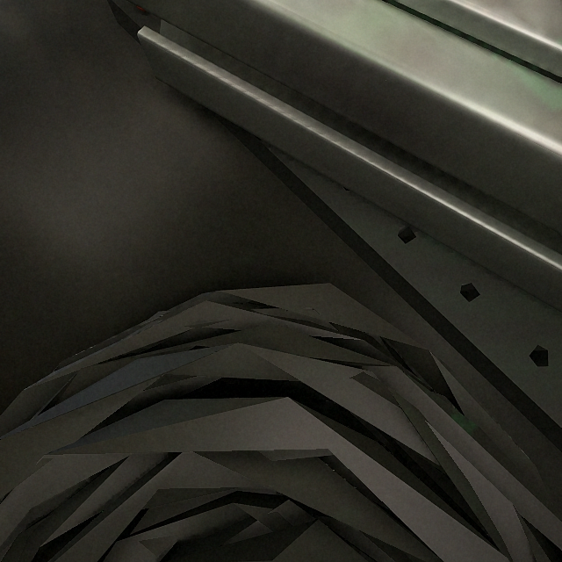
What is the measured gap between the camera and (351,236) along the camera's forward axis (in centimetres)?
9.0

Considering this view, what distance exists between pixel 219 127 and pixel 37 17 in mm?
105

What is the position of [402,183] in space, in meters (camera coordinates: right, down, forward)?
(0.033, -0.027, 0.073)

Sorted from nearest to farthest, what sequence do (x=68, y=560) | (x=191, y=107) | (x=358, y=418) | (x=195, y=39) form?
(x=68, y=560) < (x=358, y=418) < (x=195, y=39) < (x=191, y=107)

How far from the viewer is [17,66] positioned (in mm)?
115

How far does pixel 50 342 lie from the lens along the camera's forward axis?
0.282 feet

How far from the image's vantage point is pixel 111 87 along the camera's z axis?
11.2 centimetres

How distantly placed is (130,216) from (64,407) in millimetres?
71

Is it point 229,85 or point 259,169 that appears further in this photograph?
point 259,169

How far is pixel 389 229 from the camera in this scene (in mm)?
86

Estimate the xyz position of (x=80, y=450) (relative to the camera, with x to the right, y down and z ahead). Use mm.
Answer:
(-33, 28, 44)

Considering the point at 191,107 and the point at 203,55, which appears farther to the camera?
the point at 191,107

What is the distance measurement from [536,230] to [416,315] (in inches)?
1.52

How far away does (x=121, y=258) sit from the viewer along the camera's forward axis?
0.09 meters

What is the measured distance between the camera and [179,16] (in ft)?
0.23

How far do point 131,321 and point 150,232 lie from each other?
0.104 ft

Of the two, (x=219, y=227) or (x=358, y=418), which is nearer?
(x=358, y=418)

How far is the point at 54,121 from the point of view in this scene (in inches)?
4.24

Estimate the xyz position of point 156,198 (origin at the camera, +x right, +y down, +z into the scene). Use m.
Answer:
(-0.046, -0.031, 0.099)

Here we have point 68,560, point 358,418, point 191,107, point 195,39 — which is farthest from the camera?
point 191,107

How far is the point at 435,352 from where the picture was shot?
8.7cm

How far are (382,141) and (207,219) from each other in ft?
0.20

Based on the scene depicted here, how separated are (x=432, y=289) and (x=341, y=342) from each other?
1.58 inches
